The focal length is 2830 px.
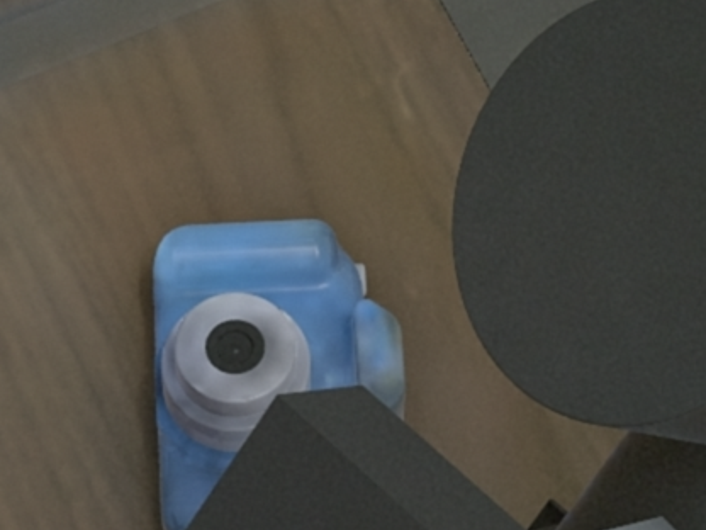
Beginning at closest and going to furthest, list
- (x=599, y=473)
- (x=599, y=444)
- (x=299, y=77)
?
(x=599, y=473) → (x=599, y=444) → (x=299, y=77)

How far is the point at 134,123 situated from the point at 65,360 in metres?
0.070

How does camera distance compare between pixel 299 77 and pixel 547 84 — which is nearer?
pixel 547 84

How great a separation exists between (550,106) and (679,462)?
7.9 centimetres

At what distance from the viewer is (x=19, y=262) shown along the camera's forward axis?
0.718m

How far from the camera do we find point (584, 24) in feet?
1.219

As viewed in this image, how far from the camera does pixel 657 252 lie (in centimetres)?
36.0

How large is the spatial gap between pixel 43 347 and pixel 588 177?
358 mm

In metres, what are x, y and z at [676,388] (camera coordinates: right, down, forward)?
(0.041, 0.015, 0.355)

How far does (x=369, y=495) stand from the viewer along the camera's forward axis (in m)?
0.372

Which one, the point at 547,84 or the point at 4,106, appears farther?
the point at 4,106

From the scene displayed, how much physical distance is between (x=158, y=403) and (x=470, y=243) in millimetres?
304

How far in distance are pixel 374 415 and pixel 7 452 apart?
0.315m

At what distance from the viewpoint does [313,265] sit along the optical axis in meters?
0.687

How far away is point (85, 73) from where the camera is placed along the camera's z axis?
743 millimetres

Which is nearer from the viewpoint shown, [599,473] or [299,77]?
[599,473]

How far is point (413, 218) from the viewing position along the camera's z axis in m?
0.725

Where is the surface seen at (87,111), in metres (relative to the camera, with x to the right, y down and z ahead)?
(-0.069, -0.040, 0.738)

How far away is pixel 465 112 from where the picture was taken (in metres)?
0.739

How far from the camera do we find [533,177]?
0.373 meters

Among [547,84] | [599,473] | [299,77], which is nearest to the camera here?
[547,84]

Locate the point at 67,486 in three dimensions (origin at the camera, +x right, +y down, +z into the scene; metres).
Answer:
(-0.070, 0.054, 0.690)

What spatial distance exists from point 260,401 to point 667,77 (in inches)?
11.93
